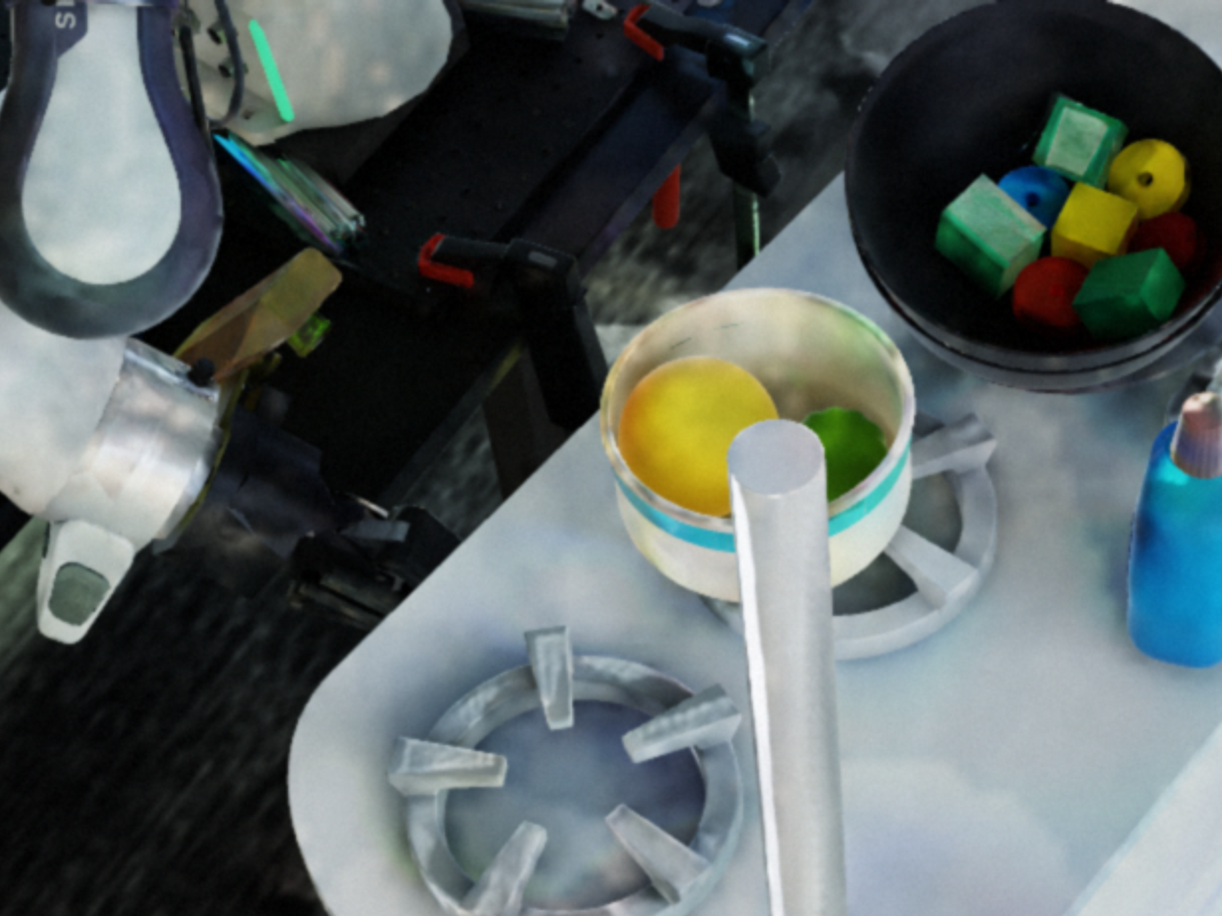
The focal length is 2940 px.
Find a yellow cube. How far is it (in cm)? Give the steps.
Location: (1081, 229)
Edges: (1081, 263), (1108, 192)
Span in pixels = sqrt((1108 - 1081)^2 + (263 - 192)^2) = 76 px
Real span: about 3.2 cm
Distance from the camera = focal length * real span / span in pixels = 2940 * 3.2 / 76 = 123.8 cm
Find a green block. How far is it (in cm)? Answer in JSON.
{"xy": [1079, 157], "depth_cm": 125.3}
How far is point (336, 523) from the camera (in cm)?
128.2
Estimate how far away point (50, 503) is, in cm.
124.9
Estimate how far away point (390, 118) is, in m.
1.82
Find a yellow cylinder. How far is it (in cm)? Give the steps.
Location: (1151, 163)
Edges: (1122, 150), (1180, 207)
Span in pixels = sqrt((1180 - 1122)^2 + (207 - 150)^2) = 81 px
Real span: about 3.6 cm
Distance from the camera = focal length * real span / span in pixels = 2940 * 3.6 / 81 = 130.7 cm
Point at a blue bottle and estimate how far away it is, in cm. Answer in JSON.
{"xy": [1215, 571], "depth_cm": 110.7}
